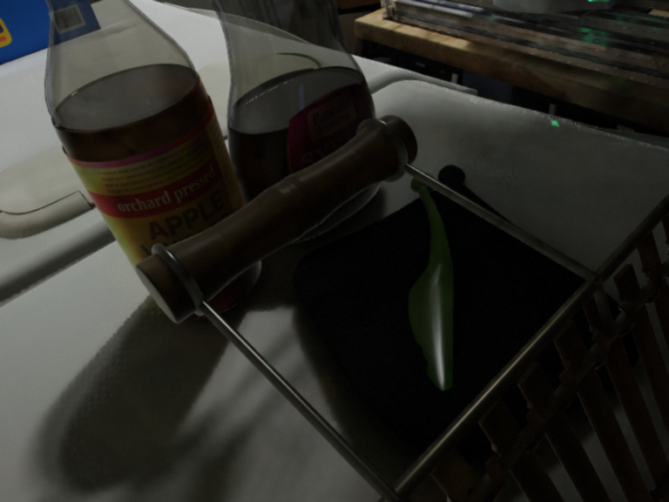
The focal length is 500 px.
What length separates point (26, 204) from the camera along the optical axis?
1.193 feet

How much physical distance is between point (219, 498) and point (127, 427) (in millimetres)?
61

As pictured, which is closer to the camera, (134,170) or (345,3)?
(134,170)

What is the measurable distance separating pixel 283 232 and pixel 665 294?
119 millimetres

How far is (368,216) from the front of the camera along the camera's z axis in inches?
12.63

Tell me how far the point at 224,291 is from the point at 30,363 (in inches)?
4.42

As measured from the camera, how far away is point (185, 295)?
12.5cm

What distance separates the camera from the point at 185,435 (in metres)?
0.223

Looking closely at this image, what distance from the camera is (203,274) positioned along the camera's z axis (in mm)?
128

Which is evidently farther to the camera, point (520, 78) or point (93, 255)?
point (520, 78)

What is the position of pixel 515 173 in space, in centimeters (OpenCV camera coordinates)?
(12.0, -5.1, 33.1)

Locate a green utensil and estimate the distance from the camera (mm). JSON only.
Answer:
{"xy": [427, 326], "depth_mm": 222}

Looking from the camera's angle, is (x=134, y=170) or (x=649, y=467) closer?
(x=649, y=467)

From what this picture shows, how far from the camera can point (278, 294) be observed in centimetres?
28.1

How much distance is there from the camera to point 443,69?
80.3 cm

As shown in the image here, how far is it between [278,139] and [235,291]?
0.084 meters

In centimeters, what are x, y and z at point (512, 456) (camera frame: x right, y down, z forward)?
(4.0, 4.7, 11.3)

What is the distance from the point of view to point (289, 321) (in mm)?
264

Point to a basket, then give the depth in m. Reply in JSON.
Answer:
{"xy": [394, 141], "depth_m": 0.157}
